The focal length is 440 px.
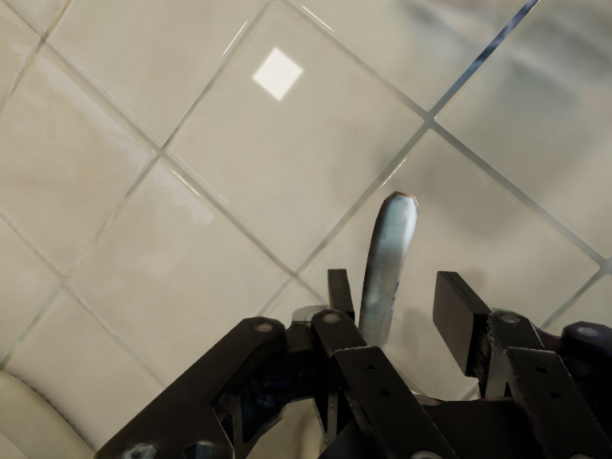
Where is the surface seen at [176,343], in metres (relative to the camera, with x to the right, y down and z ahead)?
(-0.080, 0.071, 0.273)

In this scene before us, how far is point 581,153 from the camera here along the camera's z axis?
216mm

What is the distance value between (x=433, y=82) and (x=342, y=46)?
5.3 cm

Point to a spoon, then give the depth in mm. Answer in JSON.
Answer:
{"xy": [402, 229], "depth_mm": 147}

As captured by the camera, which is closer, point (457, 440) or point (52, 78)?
point (457, 440)

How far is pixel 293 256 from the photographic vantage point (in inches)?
9.93

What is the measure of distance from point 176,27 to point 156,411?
240 mm

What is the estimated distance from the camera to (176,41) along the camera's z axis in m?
0.262

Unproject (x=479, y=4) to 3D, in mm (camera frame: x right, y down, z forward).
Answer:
(88, -114, 223)

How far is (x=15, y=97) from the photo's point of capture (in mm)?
291

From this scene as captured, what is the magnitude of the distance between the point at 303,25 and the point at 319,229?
11.4 centimetres

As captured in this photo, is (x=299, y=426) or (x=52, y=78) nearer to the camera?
(x=299, y=426)

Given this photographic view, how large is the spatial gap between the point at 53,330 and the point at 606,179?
33.7 centimetres

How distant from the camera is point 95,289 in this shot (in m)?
0.284

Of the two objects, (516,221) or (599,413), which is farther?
(516,221)

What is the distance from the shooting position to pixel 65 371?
293 millimetres

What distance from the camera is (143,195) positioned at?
273 mm

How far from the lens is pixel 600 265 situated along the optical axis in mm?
217
